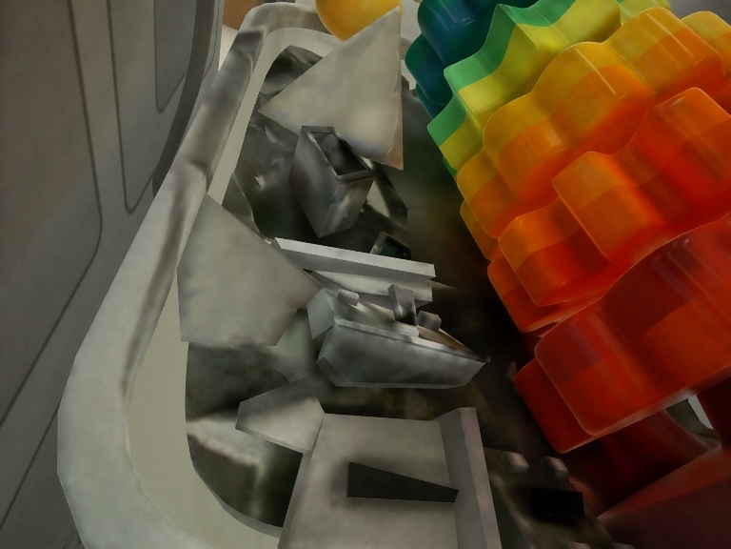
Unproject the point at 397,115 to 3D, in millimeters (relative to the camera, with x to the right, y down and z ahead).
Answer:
(14, -72, 196)

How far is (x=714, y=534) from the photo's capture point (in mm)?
96

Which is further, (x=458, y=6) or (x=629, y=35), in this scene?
(x=458, y=6)

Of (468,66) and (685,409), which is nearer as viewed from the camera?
(468,66)

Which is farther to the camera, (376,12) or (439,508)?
(376,12)

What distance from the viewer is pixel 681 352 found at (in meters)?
0.106

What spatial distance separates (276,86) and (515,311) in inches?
7.26

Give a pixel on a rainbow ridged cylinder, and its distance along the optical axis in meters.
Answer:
(679, 307), 0.106 meters

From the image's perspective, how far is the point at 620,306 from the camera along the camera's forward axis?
12.0 cm

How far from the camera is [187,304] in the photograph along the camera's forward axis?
0.458 ft

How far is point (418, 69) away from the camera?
0.219 metres

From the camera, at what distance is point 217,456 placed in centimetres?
12.8

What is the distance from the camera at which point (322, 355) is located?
11.2 cm

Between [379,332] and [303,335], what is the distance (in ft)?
0.153

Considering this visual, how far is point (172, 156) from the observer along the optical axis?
23.2 centimetres

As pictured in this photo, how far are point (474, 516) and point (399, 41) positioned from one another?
0.662ft

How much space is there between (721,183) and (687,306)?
3.7 cm

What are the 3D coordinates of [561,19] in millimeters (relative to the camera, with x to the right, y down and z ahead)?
(76, -99, 169)
